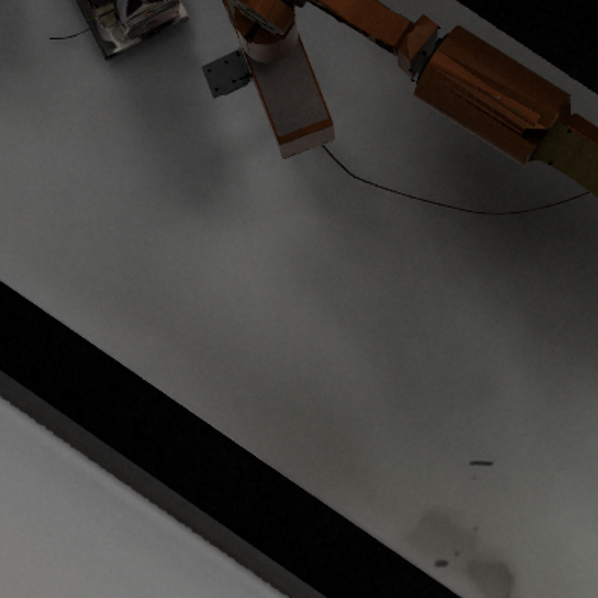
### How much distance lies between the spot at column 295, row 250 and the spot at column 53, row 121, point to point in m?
0.22

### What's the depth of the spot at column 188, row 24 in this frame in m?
2.45

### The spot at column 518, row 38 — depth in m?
3.19

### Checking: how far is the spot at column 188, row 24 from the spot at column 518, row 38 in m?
0.81

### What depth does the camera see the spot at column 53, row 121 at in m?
2.45

